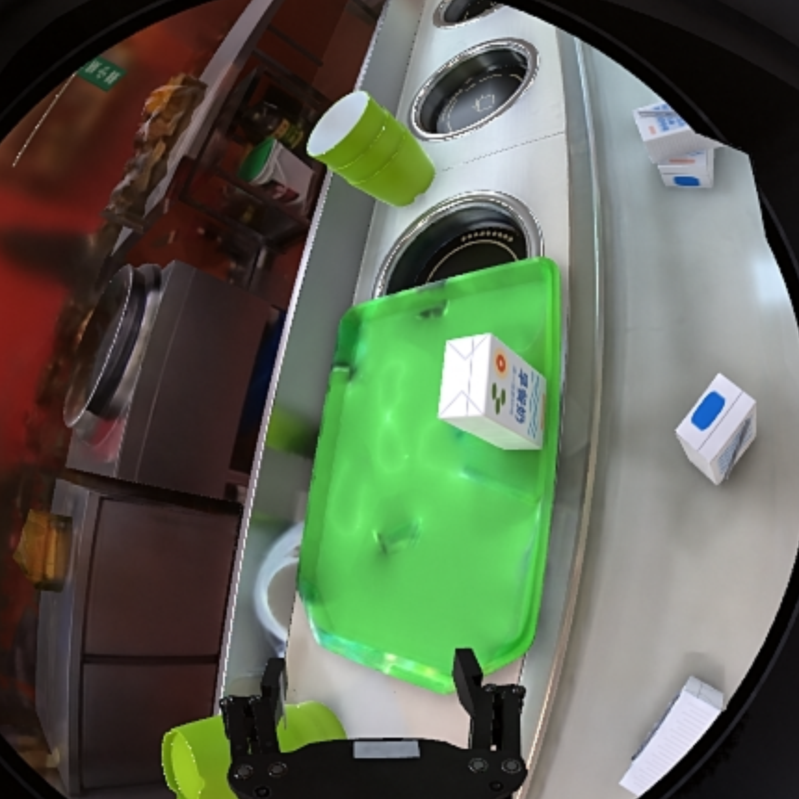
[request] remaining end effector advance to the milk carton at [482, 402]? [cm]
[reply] 15.2cm
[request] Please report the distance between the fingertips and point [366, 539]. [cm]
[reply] 31.5cm
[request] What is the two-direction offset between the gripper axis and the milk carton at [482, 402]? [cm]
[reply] 8.2cm to the right; 9.4cm up
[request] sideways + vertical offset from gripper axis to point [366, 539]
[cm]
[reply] 0.7cm to the right; 7.0cm down
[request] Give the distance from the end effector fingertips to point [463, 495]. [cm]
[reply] 26.5cm
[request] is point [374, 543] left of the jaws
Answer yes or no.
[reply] No
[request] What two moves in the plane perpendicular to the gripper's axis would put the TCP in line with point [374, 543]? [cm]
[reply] 1.5cm to the right; 7.1cm down
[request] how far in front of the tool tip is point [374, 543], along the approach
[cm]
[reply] 29.8cm
